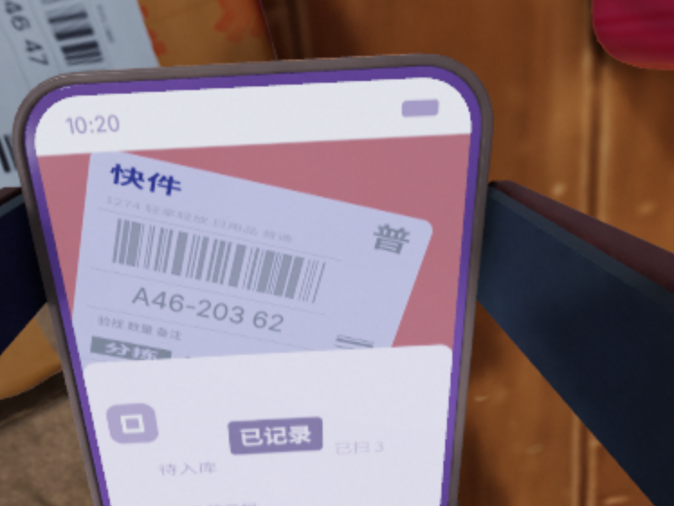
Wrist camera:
**Question:** I want the one farther from the camera, the spot at pixel (570, 148) or the smartphone at (186, 319).
**Answer:** The spot at pixel (570, 148), I'd say.

**Question:** I want the one farther from the camera, the spot at pixel (505, 361) or the spot at pixel (184, 117).
**Answer:** The spot at pixel (505, 361), I'd say.

**Question:** I want the one farther from the camera, the spot at pixel (582, 108) or the spot at pixel (318, 325).
**Answer:** The spot at pixel (582, 108), I'd say.

**Question:** What's the length of the vector from the smartphone at (186, 319) to the spot at pixel (318, 325)?
**Answer:** Around 0.024 meters, point to point.

**Question:** Measure the spot at pixel (184, 117) to the spot at pixel (570, 148), straight line.
**Answer:** About 0.265 meters, straight-line.

**Question:** If I'm looking through this camera, how far away is the spot at pixel (136, 469)?
**Answer:** It's about 0.103 meters away.

